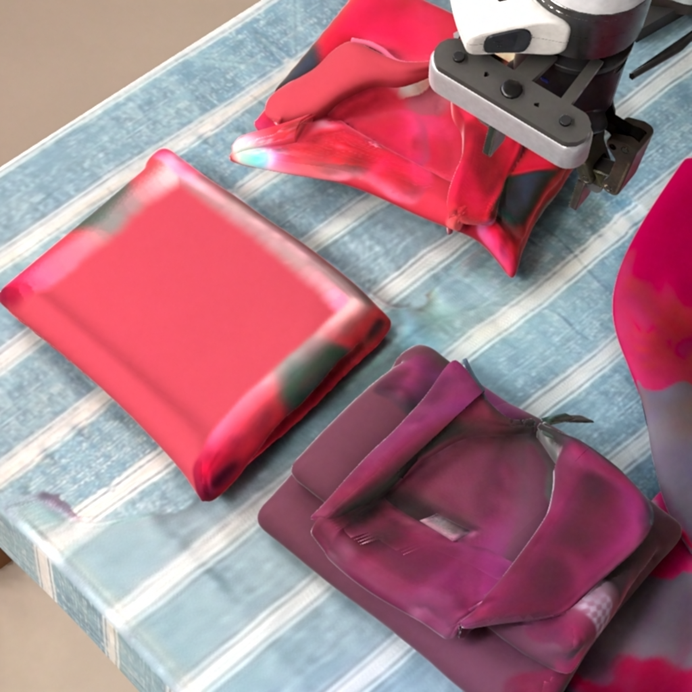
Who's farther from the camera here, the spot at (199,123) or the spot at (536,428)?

The spot at (199,123)

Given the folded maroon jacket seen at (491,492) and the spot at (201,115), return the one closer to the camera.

The folded maroon jacket seen at (491,492)

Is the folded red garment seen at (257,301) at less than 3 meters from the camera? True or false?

True

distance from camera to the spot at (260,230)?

1.53 meters

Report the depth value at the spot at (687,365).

1.50 meters

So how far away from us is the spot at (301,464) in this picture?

1.39 meters

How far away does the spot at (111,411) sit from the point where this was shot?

1.49 meters

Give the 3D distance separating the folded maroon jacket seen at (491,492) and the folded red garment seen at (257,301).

0.25 meters

